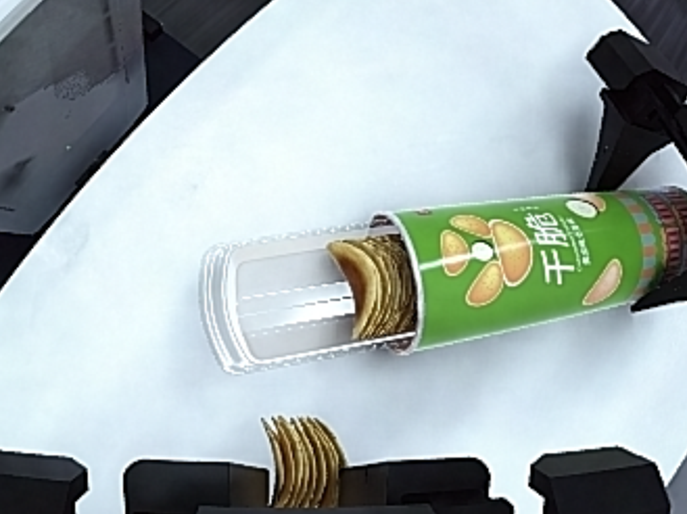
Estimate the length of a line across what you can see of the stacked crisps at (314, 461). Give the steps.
Physical size ~ 2.7 cm
Edges: (273, 461), (346, 461)
Apparent size = 346 - 273 = 73 px
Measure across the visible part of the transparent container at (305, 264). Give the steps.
Physical size ~ 5.7 cm
Edges: (292, 232), (314, 361)
Apparent size = sqrt((314 - 292)**2 + (361 - 232)**2) = 131 px
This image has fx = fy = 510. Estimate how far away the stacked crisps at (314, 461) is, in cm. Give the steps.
Distance from the camera = focal length * physical size / apparent size = 510 * 2.7 / 73 = 18.9 cm
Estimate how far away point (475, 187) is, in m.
0.281
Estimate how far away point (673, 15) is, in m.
1.069
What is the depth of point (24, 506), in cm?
9.9
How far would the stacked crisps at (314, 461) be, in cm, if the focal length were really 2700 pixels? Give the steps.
Distance from the camera = focal length * physical size / apparent size = 2700 * 2.7 / 73 = 99.9 cm
